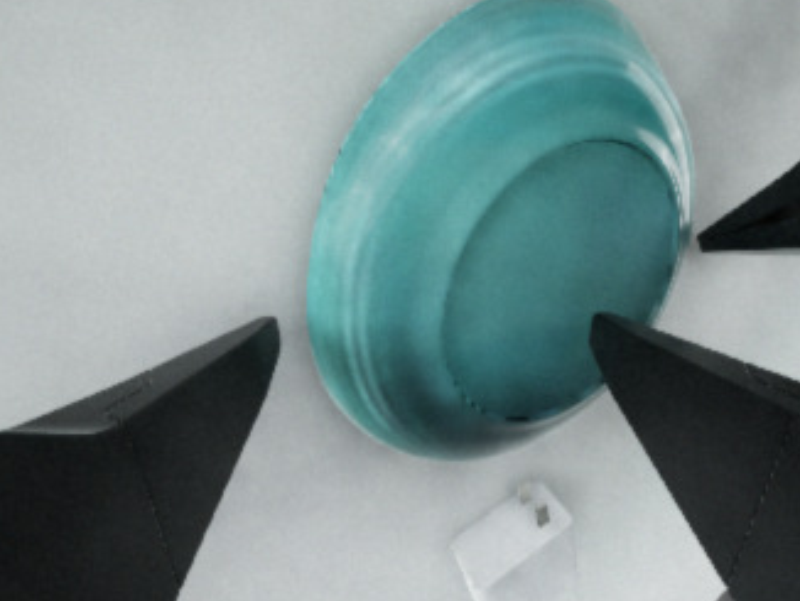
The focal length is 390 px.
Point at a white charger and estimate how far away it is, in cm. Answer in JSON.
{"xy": [531, 545], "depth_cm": 18.8}
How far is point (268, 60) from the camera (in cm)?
9.6
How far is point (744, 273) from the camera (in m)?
0.233
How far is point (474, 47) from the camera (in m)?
0.106
